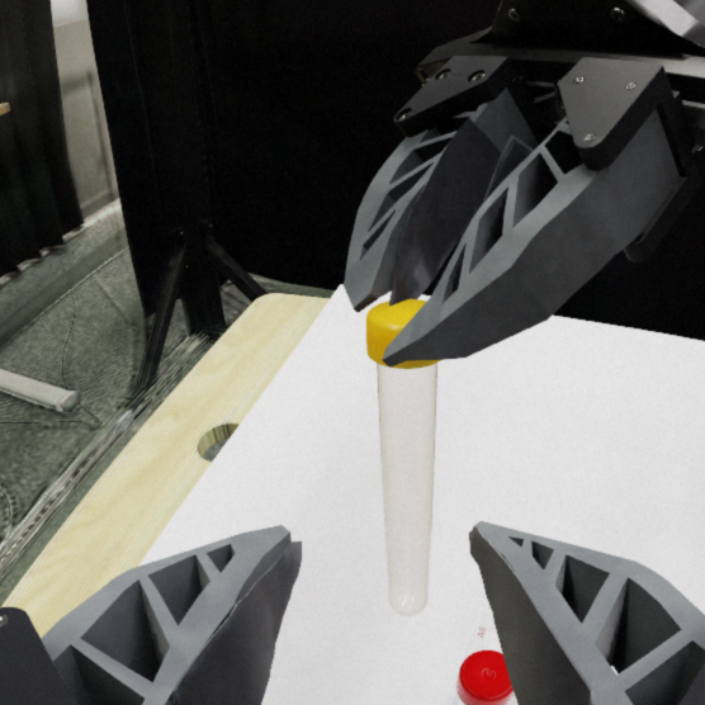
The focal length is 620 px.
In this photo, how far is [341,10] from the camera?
4.053 ft

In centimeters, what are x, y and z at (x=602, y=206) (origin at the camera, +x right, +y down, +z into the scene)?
(5.5, -3.4, 12.9)

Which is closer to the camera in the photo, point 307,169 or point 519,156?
point 519,156

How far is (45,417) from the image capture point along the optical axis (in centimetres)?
148.0

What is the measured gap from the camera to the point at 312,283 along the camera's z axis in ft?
5.689

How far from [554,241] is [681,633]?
0.288 feet

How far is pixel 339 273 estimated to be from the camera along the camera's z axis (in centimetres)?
167.6

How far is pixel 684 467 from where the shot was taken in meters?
0.429

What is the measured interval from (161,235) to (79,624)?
1612 millimetres

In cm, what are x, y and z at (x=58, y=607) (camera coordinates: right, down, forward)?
(-20.8, 17.2, 37.6)

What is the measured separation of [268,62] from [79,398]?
3.127 ft

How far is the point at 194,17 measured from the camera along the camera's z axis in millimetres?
1335

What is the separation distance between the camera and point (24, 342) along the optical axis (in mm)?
1796

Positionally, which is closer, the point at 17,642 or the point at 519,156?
the point at 17,642

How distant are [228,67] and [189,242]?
1.500ft

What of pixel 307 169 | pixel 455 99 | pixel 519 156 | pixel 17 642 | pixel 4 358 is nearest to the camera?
pixel 17 642

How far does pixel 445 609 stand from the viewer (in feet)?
1.141

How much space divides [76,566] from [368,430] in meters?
0.248

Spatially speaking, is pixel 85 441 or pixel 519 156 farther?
pixel 85 441

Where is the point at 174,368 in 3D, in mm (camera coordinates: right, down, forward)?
(-461, 36, 1565)

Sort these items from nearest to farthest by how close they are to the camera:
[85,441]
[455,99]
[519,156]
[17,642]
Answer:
[17,642], [519,156], [455,99], [85,441]

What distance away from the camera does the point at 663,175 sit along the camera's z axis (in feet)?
0.449

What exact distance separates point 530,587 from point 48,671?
63mm
